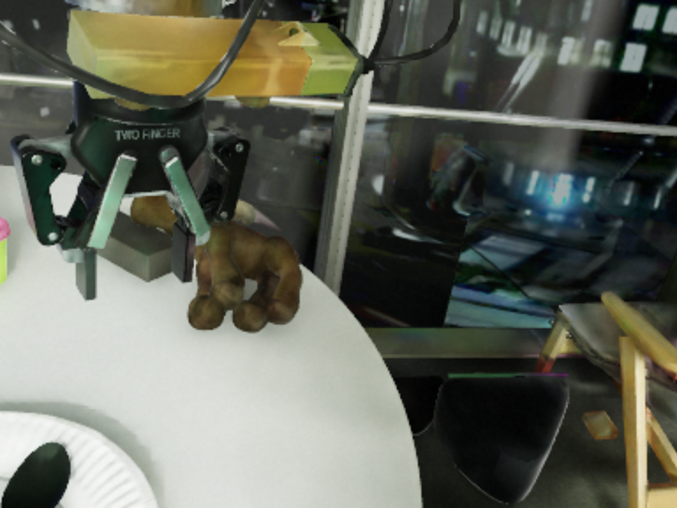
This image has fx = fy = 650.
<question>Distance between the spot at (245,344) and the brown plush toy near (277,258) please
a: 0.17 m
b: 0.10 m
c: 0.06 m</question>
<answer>b</answer>
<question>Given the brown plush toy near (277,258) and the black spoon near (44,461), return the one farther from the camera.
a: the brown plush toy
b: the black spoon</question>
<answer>a</answer>
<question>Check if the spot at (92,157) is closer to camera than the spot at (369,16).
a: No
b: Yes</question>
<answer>b</answer>
